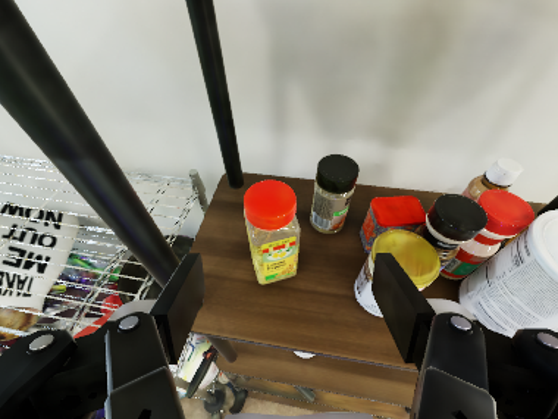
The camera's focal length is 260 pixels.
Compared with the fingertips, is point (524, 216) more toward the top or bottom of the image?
Top
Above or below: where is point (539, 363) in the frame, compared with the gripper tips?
Below
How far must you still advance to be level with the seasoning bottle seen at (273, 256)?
6.4 in
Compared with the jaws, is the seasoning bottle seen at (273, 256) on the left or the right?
Left
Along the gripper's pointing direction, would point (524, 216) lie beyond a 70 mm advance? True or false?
True
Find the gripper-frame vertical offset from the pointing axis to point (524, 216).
Down by 1.5 in
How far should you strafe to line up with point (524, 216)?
Right by 9.9 in
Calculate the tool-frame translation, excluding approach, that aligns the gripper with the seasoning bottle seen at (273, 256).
Left by 0.5 in / down by 3.8 in
